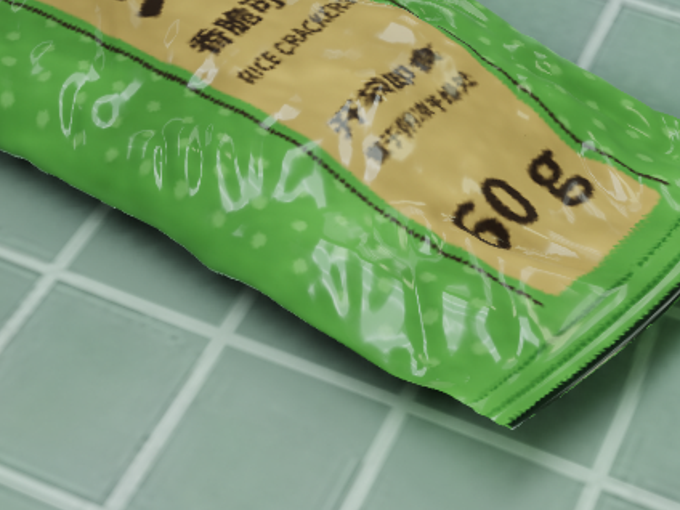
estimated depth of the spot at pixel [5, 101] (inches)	13
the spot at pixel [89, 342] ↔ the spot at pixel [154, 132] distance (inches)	2
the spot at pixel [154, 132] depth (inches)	13
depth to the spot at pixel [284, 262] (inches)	12
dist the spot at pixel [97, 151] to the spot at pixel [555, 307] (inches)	4
